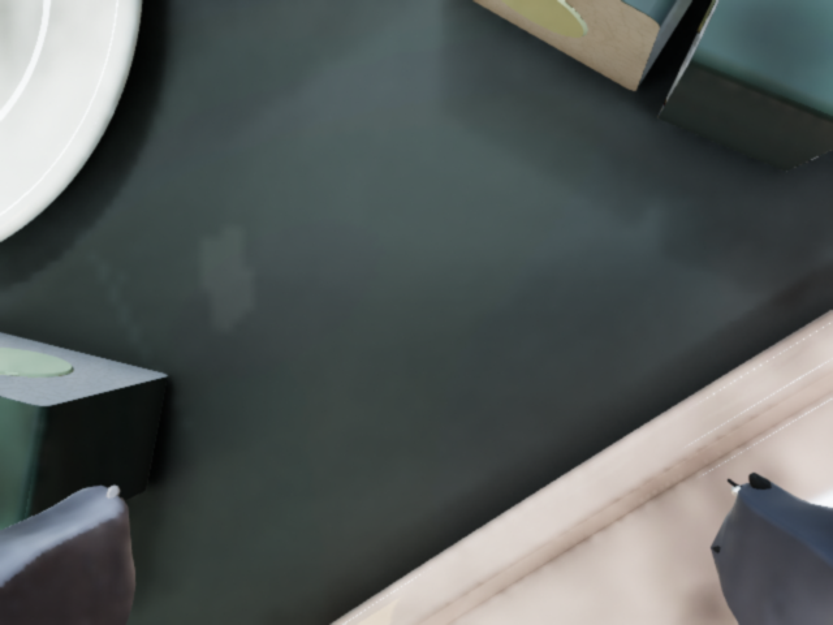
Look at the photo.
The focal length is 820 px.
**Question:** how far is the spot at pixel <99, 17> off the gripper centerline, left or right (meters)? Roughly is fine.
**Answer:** Left 0.05 meters.

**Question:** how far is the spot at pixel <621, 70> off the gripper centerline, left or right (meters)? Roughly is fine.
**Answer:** Right 0.03 meters.

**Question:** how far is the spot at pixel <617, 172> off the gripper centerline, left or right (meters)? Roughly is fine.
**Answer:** Right 0.03 meters.

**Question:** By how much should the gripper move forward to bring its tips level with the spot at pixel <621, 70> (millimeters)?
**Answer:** 64 millimeters.

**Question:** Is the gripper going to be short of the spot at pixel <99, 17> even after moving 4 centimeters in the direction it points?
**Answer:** Yes.

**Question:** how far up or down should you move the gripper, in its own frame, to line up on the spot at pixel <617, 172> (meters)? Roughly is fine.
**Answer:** Up 0.02 meters.

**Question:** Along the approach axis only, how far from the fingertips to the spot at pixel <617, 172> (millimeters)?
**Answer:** 65 millimeters.

